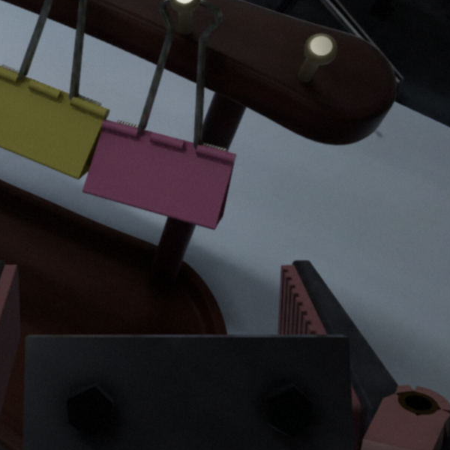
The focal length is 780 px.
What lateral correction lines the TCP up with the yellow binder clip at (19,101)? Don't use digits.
left: forty-six millimetres

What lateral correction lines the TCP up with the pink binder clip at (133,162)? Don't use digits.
left: three millimetres

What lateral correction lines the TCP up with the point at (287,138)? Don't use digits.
right: one hundred millimetres

